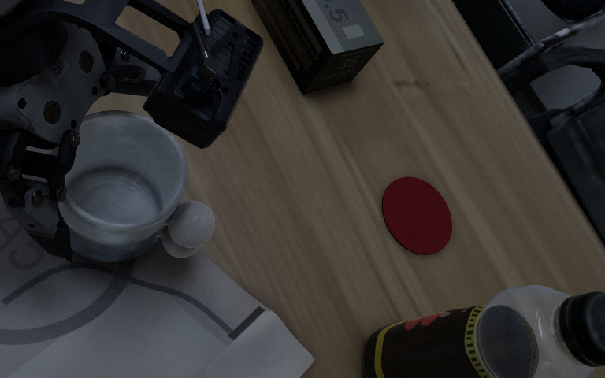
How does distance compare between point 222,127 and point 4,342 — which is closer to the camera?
point 222,127

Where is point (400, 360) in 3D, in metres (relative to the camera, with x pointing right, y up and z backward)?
(0.080, -0.140, -0.409)

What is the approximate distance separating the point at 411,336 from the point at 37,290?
11.59 inches

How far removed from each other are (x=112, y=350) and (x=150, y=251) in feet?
0.273

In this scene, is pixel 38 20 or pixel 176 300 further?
pixel 176 300

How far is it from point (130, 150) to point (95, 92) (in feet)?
0.353

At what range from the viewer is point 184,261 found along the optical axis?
43.4 centimetres

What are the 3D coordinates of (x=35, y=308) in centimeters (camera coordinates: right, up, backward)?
(-20.0, -8.9, -37.6)

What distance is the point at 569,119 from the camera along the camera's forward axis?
1.220m

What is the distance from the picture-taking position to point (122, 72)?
314mm

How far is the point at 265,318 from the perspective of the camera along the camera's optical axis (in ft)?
1.405

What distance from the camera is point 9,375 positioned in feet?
1.160

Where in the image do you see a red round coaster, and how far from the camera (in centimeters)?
(425, 223), 55.7 centimeters

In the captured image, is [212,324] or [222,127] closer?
[222,127]

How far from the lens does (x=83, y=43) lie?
0.286 meters

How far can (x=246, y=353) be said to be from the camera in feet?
1.371

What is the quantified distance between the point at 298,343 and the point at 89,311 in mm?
175

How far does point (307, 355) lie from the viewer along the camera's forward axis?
44.4 cm
